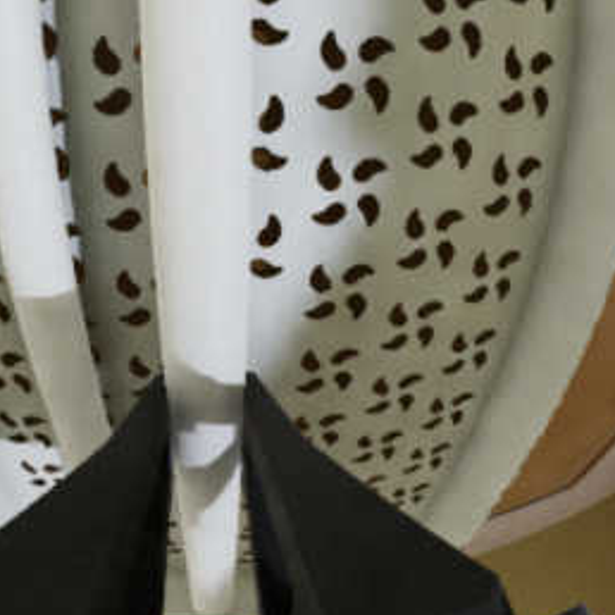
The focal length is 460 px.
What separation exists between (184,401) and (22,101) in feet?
0.226

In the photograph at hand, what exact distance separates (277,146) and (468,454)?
0.517 feet

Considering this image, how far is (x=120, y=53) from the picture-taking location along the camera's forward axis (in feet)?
0.269

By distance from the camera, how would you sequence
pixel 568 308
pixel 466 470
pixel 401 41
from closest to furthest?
pixel 401 41 < pixel 568 308 < pixel 466 470

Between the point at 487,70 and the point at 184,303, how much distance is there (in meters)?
0.093

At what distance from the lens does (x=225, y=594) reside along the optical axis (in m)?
0.161

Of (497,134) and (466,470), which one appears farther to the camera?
(466,470)

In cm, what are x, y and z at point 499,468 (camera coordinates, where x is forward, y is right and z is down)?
(16.9, 7.7, 6.6)

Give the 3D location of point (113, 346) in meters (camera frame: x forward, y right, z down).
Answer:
(0.126, -0.055, 0.013)

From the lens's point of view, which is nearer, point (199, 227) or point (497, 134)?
point (199, 227)

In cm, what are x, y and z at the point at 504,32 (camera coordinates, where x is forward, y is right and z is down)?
(9.8, 5.5, -6.5)

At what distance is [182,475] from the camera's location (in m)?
0.108

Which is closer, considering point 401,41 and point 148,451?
point 148,451

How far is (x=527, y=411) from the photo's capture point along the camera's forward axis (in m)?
0.153

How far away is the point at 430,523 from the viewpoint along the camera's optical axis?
224 millimetres

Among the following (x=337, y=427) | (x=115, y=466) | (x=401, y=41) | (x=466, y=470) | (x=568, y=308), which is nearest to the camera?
(x=115, y=466)

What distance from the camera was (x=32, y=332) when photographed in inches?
3.93

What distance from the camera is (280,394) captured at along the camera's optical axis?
0.487 ft

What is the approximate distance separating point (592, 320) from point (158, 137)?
0.126m

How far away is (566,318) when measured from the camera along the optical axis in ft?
0.434

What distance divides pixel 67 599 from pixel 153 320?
0.303 ft

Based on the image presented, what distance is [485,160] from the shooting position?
0.117 meters

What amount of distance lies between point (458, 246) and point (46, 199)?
10.9 centimetres
